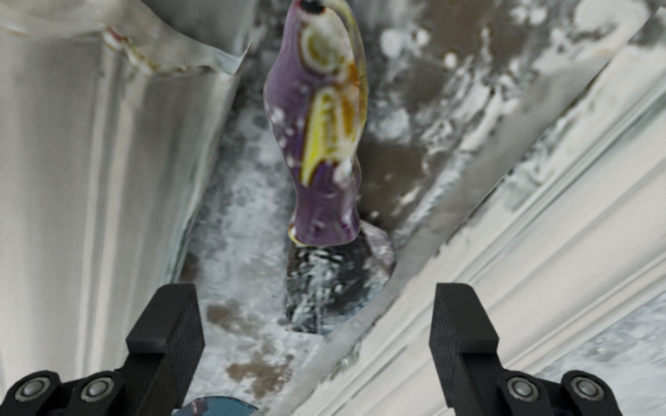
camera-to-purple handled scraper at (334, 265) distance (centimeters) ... 20
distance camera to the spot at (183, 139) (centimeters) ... 15
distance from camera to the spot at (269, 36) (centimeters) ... 14
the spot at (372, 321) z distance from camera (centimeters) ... 24
